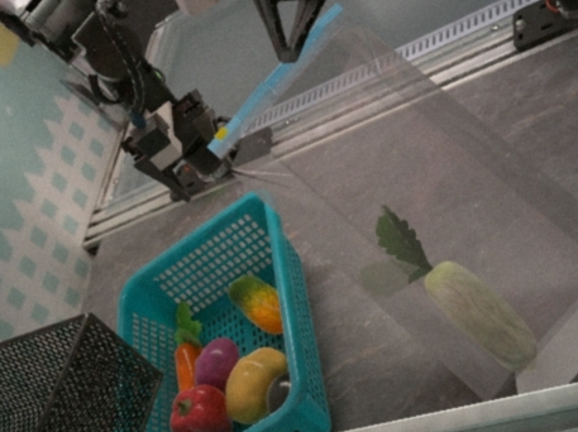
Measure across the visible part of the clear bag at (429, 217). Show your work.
Actual size ≈ 19.5 cm
Endpoints: (364, 292), (500, 136)
Size in the image = √((500 − 364)² + (292 − 136)²) = 207 px
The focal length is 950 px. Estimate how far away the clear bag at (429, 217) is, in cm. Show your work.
Distance = focal length × actual size / size in the image = 950 × 19.5 / 207 = 89.5 cm
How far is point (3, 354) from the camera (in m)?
0.74
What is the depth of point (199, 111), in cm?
106.2
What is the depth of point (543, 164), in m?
1.05
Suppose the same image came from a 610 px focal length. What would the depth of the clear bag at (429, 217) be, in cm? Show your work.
Distance = focal length × actual size / size in the image = 610 × 19.5 / 207 = 57.5 cm
